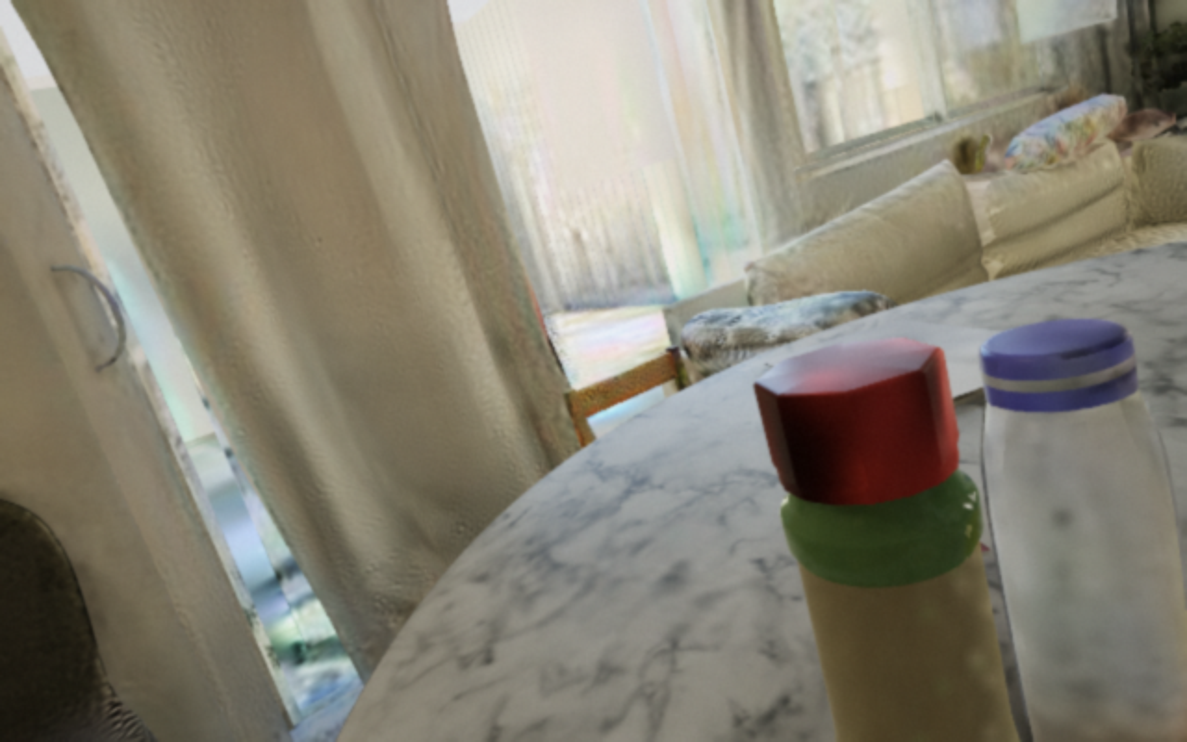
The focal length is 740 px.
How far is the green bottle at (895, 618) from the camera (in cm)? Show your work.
True span ≈ 2.2 cm
Edge pixels: (814, 632), (990, 603)
Span in the image = √((990 - 814)² + (632 - 603)²) = 178 px
Depth = focal length × true span / span in the image = 740 × 2.2 / 178 = 9.1 cm
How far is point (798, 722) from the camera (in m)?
0.28
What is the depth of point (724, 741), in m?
0.28
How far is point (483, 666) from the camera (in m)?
0.37
